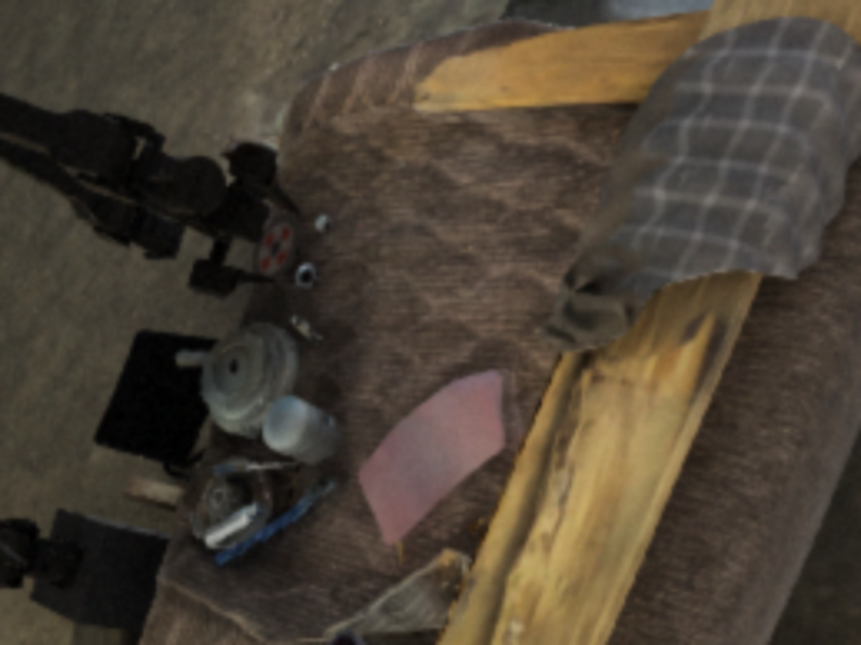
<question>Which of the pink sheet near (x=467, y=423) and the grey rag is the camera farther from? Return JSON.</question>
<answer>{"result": "pink sheet"}</answer>
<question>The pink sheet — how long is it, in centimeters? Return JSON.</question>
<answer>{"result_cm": 18.0}</answer>
